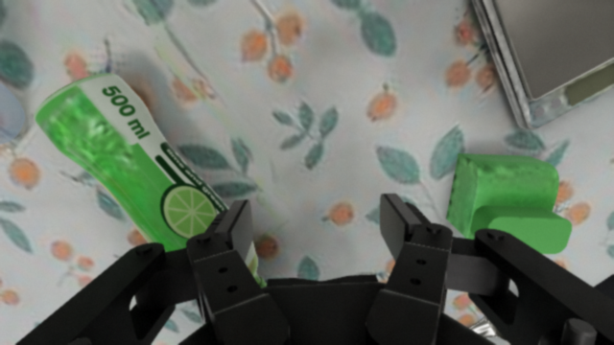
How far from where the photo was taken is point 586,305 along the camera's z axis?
69 millimetres

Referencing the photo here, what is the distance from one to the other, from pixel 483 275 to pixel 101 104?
0.224m

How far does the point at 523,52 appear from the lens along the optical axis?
0.706 feet

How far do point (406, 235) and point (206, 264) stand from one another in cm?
7.3

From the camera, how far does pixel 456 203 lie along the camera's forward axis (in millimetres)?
256

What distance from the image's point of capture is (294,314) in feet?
0.234

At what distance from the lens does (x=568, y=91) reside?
22.9 cm

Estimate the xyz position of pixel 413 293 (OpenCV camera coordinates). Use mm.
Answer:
(24, 27, 68)

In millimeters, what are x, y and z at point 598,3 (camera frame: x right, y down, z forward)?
(199, -116, 206)

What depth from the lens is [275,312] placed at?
0.060 metres

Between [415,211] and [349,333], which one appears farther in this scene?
[415,211]

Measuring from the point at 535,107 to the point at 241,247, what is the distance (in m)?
0.244

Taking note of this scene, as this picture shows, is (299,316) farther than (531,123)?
No

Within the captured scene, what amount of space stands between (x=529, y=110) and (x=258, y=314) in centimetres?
26.3

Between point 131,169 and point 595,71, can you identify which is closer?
point 131,169

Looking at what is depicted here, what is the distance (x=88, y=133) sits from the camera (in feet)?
0.622

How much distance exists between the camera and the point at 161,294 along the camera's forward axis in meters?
0.101
